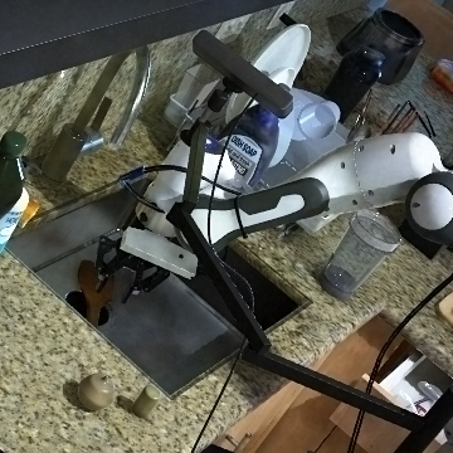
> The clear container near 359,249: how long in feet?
0.6
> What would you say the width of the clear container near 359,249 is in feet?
0.3
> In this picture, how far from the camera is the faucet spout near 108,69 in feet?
8.4
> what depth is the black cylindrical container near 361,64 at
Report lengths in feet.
10.6
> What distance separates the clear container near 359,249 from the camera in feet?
9.1
